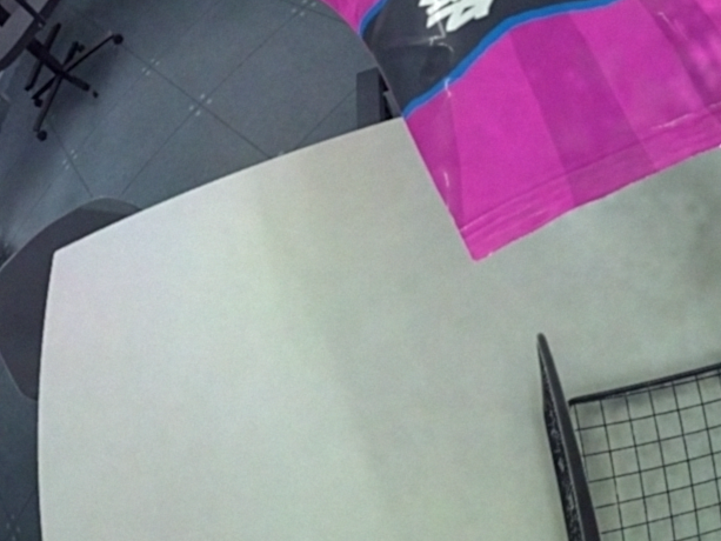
what is distance of the point at column 619, row 144 to the camera
Answer: 106 mm.
what is distance of the point at column 433, row 68 to the camera
Answer: 125 mm.
Quick one: depth of the point at column 431, row 100?
Answer: 126 mm.
Seen from the camera, which is farther off, the point at column 295, row 120 or the point at column 456, row 414?
Answer: The point at column 295, row 120.
